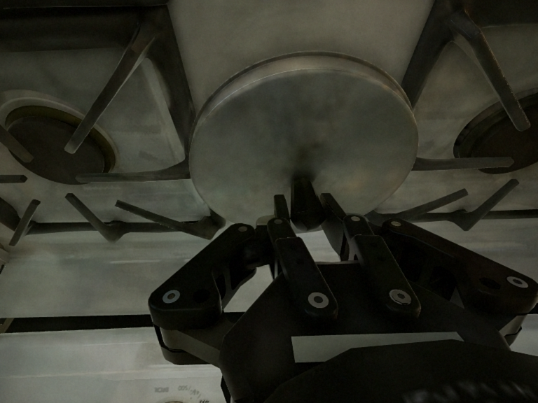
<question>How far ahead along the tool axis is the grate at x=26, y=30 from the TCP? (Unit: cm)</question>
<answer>about 1.8 cm</answer>
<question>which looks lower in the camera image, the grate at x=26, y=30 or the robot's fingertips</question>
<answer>the robot's fingertips</answer>
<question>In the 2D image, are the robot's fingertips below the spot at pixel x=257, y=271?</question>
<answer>nope</answer>
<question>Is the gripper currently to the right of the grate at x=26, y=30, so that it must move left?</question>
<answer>yep</answer>
